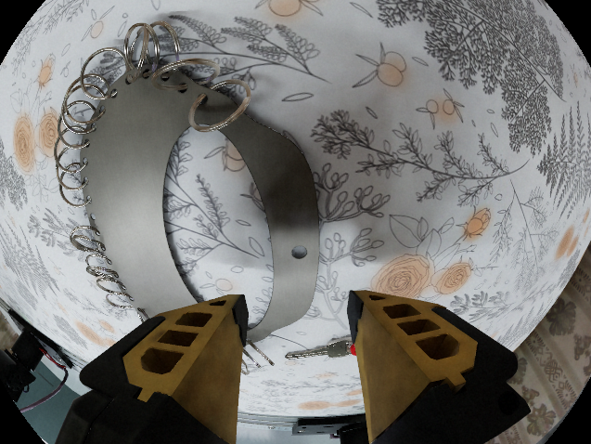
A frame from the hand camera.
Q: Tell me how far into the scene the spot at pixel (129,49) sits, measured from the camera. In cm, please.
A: Around 5.9 centimeters.
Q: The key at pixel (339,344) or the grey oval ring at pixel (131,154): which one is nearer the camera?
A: It looks like the grey oval ring is nearer.
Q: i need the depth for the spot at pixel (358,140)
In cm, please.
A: Roughly 8.2 centimeters from the viewpoint.
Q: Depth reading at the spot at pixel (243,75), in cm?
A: Close to 7.0 centimeters.
